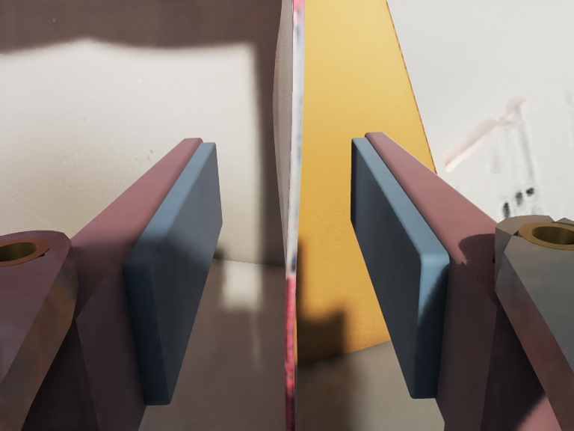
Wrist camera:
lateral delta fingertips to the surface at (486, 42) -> Probably 8.8cm right.
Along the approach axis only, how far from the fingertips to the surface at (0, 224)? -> The surface at (0, 224) is 21.0cm ahead.
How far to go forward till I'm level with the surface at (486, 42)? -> 12.4cm in the pointing direction.
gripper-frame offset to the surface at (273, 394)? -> To get to the surface at (273, 394): 0.4cm left, 10.2cm down and 5.0cm forward.
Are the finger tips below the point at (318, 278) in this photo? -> No.
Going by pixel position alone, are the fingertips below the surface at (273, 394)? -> No.
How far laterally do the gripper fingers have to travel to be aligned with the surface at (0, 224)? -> That's 19.2cm left.
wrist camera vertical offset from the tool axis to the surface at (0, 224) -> Move 9.6cm down.
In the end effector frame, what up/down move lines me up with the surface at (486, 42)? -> Around 2.4cm up, I think.
